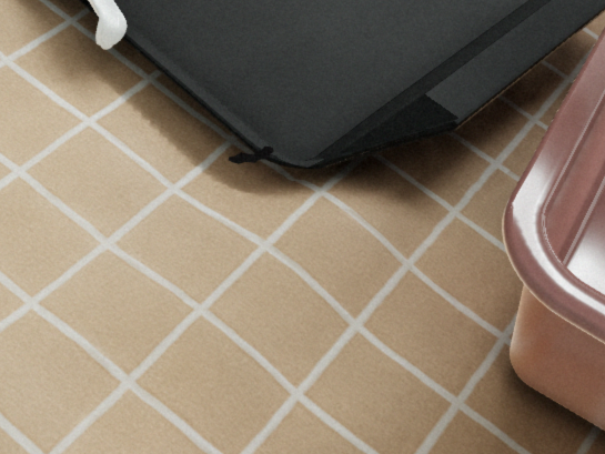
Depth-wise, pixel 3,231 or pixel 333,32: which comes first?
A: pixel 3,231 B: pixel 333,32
A
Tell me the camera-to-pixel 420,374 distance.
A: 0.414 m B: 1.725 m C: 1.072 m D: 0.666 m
A
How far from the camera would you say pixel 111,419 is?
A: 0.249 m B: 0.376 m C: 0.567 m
B
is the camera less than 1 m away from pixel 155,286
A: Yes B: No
A
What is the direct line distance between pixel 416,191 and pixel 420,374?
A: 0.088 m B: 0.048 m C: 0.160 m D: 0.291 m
A
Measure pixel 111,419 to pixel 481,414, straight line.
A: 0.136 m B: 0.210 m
A
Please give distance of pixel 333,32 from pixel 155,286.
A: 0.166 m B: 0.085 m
A
